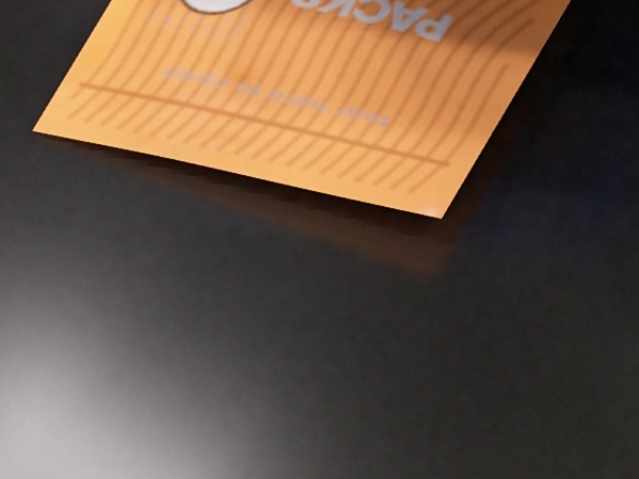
Euclidean the surface at (112, 177)–the surface at (15, 159) ... 2.4 centimeters
lens-to-surface at (463, 142) distance ... 56.9 centimeters
camera range to the surface at (532, 473) ... 53.2 centimeters
the surface at (112, 177) observed depth ... 57.4 centimeters
line length the surface at (141, 261) to the surface at (463, 142) ... 8.0 centimeters
the surface at (15, 159) depth ... 57.6 centimeters
